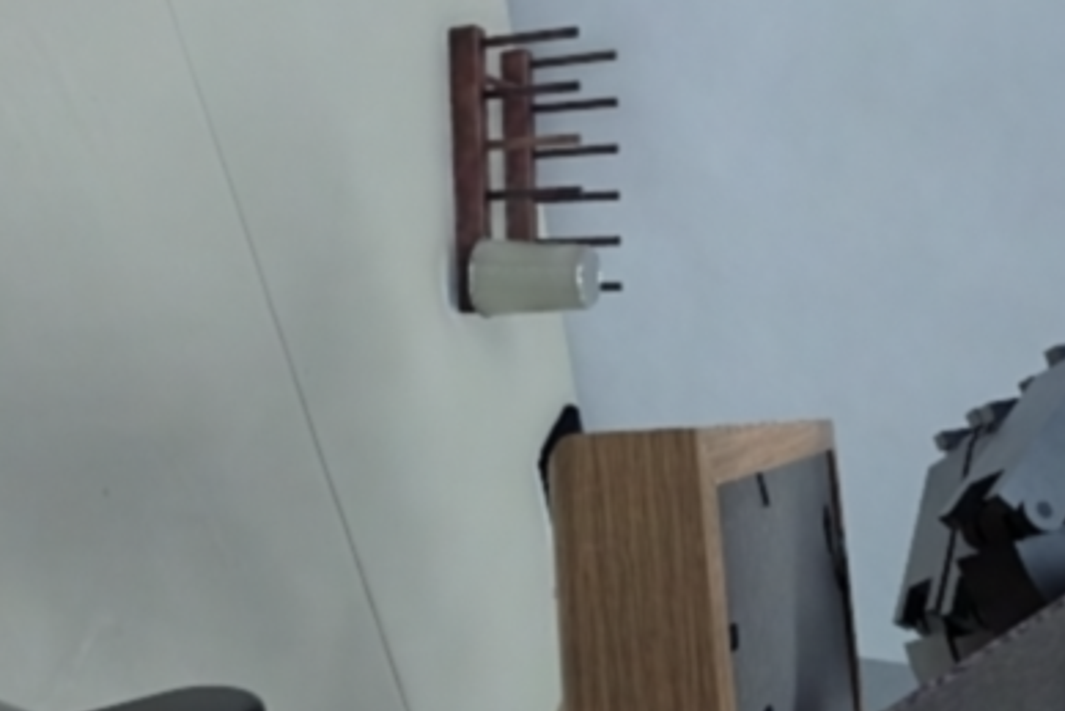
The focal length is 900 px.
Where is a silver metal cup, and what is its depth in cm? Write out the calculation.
Pixel: (517, 278)
Edge pixels: (469, 277), (600, 277)
Apparent size = 600 - 469 = 131 px
True size: about 9.5 cm
Depth = focal length * true size / apparent size = 900 * 9.5 / 131 = 65.3 cm
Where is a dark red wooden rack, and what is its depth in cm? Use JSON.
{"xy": [467, 215], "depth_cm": 67.6}
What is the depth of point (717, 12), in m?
0.733
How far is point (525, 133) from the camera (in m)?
0.758
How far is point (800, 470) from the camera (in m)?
0.225
